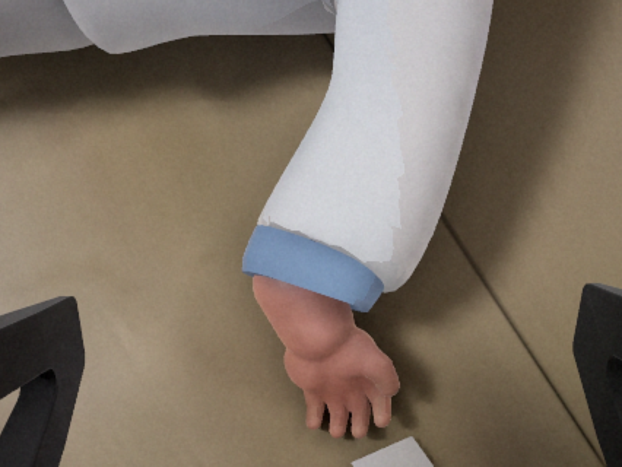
| required lateral move for the point at (95, 121) | Left. |
| required lateral move for the point at (503, 384) | Right. |
| the point at (95, 121) offset from the gripper tips along pointing direction | 17.3 cm. |
| wrist frame vert delta from the gripper axis to the point at (503, 384) | 9.8 cm down. |
| gripper advance to level with the point at (345, 158) | 10.8 cm. |
| the point at (345, 158) lateral offset from jaws | 0.7 cm right. |
